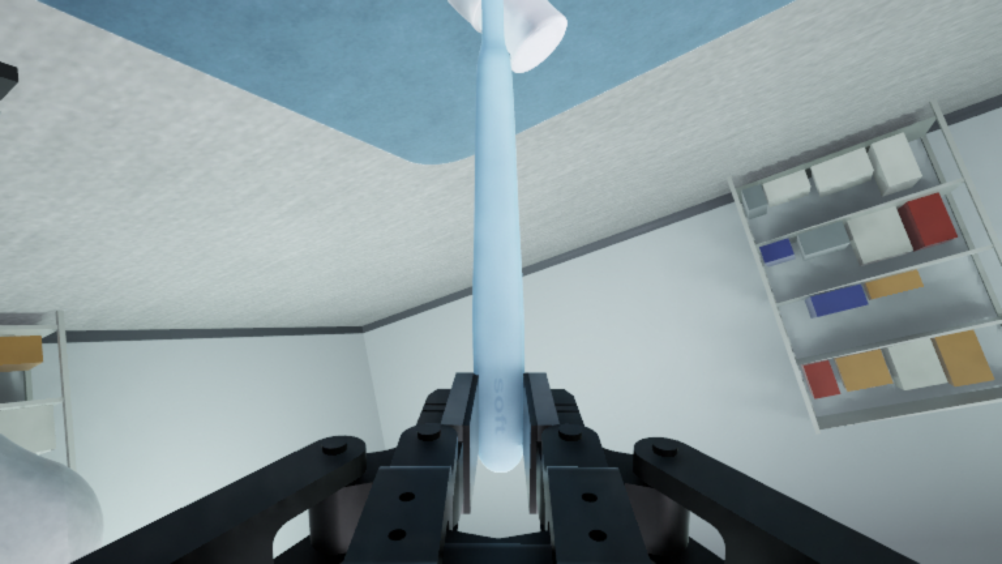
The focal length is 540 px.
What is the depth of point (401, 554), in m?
0.070
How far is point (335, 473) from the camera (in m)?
0.100
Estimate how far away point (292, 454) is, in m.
0.105
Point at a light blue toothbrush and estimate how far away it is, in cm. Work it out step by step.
Position in the image: (499, 407)
Opposite edges: (473, 236), (520, 236)
Span in the image = 520 - 473 = 47 px
Physical span ~ 1.2 cm
Depth = focal length * physical span / span in the image = 540 * 1.2 / 47 = 13.8 cm
